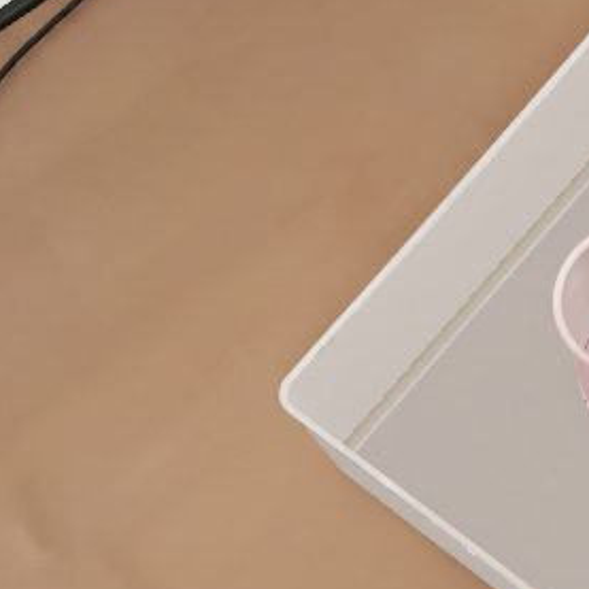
Relative to the camera, the white plastic box at (415, 394) sits at a depth of 1.25 metres.
The Euclidean distance from the surface at (439, 124) to the white plastic box at (415, 394) measures 0.17 metres.
From the lens, the surface at (132, 436) is about 1.28 metres away.
